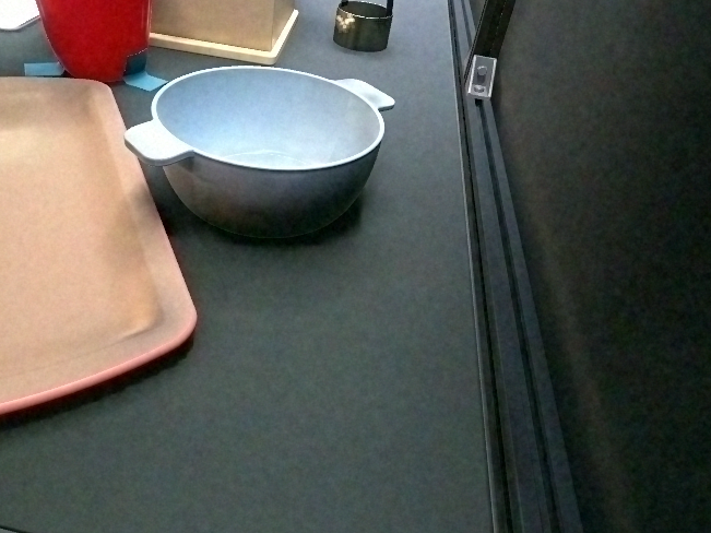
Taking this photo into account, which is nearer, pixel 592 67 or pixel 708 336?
pixel 708 336

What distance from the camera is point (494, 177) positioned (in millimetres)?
361

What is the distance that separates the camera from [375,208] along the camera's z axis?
1.111 ft

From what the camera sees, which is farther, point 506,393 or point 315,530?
point 506,393

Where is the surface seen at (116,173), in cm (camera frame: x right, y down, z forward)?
(-13.0, -5.1, 30.2)

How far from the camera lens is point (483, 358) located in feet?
0.84

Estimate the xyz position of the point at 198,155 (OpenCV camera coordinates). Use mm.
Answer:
(-72, -50, 256)

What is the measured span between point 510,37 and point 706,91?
29.6 cm

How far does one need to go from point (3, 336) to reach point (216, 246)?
103 millimetres

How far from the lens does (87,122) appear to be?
0.35 metres

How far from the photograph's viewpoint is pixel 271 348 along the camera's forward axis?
0.795 feet

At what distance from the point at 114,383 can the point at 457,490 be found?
0.430 feet

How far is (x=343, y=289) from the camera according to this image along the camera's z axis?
278 mm

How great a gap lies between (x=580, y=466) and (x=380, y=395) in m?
0.07

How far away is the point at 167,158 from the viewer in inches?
9.81

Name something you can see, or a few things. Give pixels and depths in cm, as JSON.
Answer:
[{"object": "gray bowl", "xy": [258, 133], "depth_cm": 36.2}, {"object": "metallic cylinder", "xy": [354, 27], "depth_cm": 53.1}]

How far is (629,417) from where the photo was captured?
6.89 inches

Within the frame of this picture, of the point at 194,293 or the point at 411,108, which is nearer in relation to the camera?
the point at 194,293
